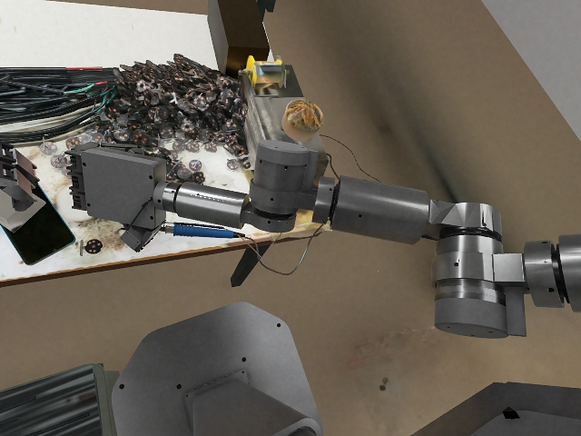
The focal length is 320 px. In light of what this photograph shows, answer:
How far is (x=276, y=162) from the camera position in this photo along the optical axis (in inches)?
14.93

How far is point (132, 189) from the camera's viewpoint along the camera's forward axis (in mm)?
434

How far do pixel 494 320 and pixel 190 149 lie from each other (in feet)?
1.88

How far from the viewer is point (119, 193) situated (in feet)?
1.44

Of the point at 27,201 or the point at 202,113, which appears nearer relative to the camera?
the point at 27,201

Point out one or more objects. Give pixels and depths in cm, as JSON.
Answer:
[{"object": "blue soldering iron", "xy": [179, 232], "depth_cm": 56.0}, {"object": "black round connector", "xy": [93, 245], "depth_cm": 52.7}, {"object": "grey crate", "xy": [108, 430], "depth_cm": 82.0}, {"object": "black cable", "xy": [44, 69], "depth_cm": 58.6}, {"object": "phone", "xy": [46, 229], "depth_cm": 51.3}]

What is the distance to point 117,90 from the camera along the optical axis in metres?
0.65

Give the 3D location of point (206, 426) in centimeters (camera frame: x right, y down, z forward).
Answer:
(-13.1, 32.5, 50.0)

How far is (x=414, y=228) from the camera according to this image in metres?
0.39

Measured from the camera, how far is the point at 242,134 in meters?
0.67

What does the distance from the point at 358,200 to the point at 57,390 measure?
92.9cm

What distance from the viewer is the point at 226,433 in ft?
1.38

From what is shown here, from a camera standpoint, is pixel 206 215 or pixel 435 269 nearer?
pixel 435 269

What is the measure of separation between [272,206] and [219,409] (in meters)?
0.43

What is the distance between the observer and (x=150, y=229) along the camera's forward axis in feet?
1.49

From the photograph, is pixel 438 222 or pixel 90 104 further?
pixel 90 104

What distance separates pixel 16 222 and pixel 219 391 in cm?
58.7

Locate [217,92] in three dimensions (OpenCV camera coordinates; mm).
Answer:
(-148, -255, 651)
